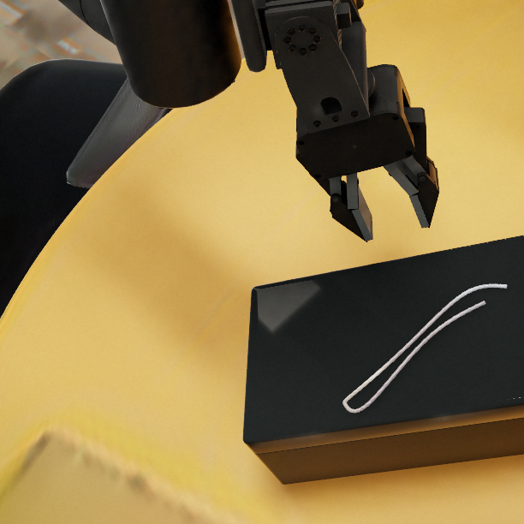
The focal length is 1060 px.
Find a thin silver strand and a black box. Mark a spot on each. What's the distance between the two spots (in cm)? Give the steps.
Thin silver strand: pixel (491, 285), depth ≈ 77.1 cm
Black box: pixel (505, 366), depth ≈ 73.2 cm
Difference across the image ≈ 5.5 cm
Depth difference = 77.1 − 73.2 = 3.9 cm
Total distance = √(difference across the image² + depth difference²) = √(5.5² + 3.9²) = 6.7 cm
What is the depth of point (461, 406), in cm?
72.7
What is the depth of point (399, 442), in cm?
76.5
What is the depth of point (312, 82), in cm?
67.6
